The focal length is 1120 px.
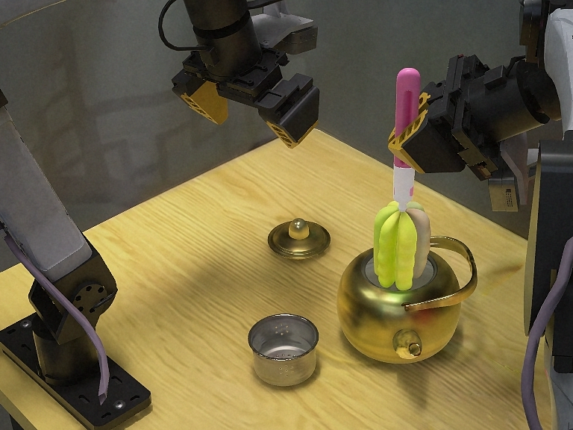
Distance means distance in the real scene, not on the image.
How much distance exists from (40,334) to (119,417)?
116 mm

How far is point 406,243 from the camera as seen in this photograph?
1.07 metres

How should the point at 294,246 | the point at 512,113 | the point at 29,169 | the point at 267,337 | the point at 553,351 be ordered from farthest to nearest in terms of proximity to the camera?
1. the point at 294,246
2. the point at 267,337
3. the point at 29,169
4. the point at 512,113
5. the point at 553,351

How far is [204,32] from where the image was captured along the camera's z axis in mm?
1066

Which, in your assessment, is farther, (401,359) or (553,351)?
(401,359)

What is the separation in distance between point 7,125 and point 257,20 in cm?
29.3

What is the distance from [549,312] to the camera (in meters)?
0.67

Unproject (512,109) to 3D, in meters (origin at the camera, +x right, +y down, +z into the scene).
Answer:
(0.185, -0.086, 0.913)

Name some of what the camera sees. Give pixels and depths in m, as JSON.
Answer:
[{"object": "gold teapot lid", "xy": [301, 243], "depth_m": 1.346}, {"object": "silver metal strainer", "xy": [265, 366], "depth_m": 1.146}, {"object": "gold metal pitcher", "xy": [418, 319], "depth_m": 1.134}, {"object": "yellow sponge brush", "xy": [406, 242], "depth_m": 1.067}]

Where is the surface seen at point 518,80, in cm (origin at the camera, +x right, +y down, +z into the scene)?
(18.8, -10.9, 91.0)

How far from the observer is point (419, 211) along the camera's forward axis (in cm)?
107.5

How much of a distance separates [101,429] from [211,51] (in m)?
0.38

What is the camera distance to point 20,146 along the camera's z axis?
99.3 cm

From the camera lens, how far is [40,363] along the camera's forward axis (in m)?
1.15

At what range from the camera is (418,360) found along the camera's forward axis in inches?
46.07

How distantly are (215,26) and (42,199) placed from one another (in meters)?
0.23

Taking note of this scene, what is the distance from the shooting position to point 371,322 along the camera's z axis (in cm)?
114.2

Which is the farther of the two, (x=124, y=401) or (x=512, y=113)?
(x=124, y=401)
